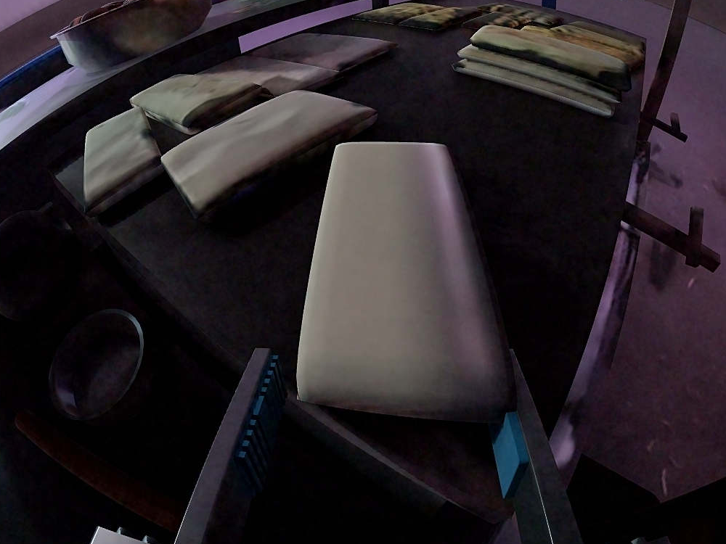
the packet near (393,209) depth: 6.7 inches.
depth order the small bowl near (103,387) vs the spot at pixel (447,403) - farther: The small bowl near (103,387).
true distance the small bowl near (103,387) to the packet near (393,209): 11.9 inches.
